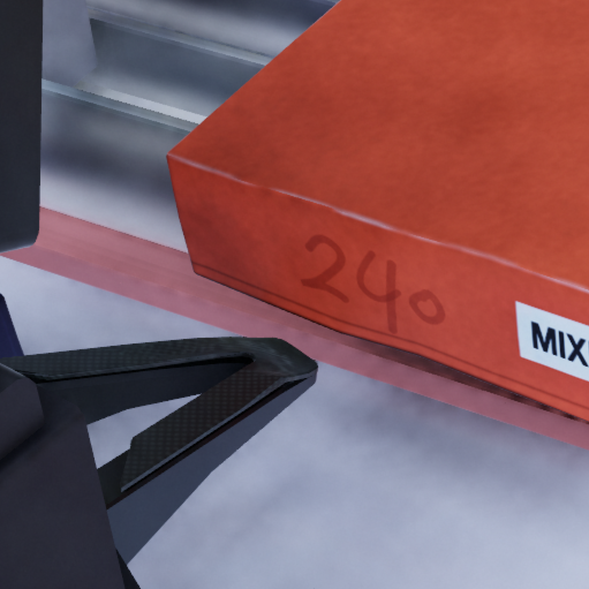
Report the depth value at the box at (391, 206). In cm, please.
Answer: 47.2 cm
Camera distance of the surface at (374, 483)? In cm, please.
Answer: 52.3 cm
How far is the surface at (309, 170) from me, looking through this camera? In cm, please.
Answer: 48.3 cm
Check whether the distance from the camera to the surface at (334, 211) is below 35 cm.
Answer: no
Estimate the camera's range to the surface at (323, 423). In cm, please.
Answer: 53.7 cm
